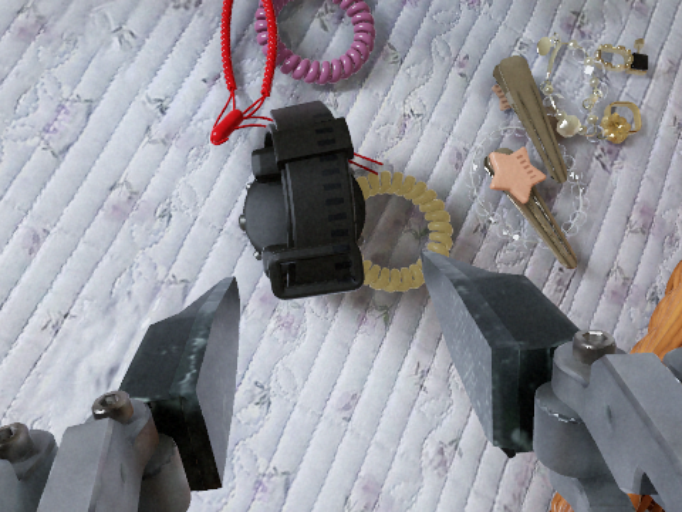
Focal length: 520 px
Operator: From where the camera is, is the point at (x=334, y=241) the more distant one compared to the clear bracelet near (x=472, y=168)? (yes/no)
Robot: No.
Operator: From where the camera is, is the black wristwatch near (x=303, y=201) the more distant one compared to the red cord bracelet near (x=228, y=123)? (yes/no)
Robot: No.
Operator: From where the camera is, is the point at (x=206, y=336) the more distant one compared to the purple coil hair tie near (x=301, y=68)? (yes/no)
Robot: No.
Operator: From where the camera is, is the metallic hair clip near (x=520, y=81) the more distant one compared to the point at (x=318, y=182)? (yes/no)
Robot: Yes.
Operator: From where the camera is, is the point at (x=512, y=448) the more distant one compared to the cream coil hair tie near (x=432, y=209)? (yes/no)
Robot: No.
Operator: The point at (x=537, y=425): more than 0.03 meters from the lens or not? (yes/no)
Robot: Yes.
